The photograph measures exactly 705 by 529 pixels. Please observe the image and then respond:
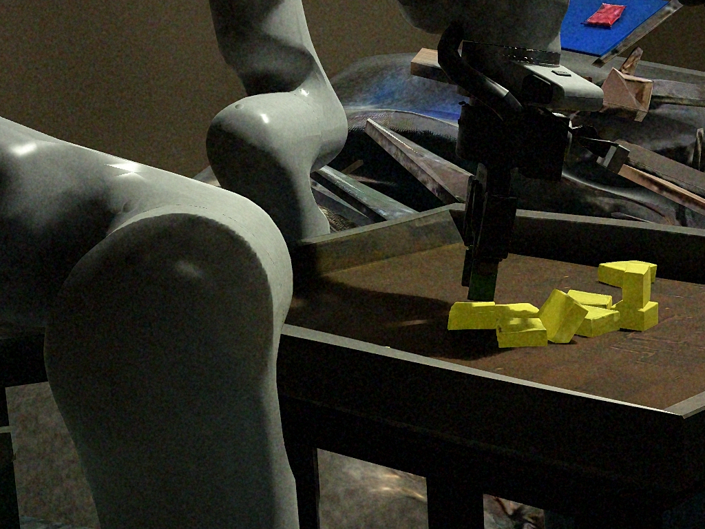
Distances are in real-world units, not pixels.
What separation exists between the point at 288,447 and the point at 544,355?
0.602 metres

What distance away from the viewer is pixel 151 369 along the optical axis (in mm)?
622

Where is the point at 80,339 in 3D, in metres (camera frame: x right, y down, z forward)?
(-0.124, 0.034, 0.627)

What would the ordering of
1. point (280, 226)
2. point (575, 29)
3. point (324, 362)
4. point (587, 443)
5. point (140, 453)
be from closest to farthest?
point (140, 453), point (587, 443), point (324, 362), point (280, 226), point (575, 29)

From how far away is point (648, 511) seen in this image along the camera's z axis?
99.3 centimetres

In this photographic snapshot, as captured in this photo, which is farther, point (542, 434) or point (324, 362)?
point (324, 362)

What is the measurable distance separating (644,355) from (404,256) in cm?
45.2

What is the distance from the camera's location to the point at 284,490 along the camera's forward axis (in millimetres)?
735

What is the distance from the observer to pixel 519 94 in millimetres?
1187

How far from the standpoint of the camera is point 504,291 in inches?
56.26

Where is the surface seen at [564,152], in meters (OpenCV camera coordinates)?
(0.189, -0.100, 1.226)

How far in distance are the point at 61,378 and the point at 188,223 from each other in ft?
0.342

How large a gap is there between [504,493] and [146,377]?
0.484 m

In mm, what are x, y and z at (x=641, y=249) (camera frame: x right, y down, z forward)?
(317, -16, 1509)

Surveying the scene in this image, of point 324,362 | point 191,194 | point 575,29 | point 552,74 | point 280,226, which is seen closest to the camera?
point 191,194

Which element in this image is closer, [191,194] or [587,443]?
[191,194]

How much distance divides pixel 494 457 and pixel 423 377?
0.076 meters

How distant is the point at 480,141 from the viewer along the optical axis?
3.991 feet

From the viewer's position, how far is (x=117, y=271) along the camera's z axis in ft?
2.063

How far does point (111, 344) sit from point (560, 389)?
40.0 cm

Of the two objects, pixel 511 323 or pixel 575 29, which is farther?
pixel 575 29

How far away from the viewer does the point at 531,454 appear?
94.1cm

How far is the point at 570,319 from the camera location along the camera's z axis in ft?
3.943
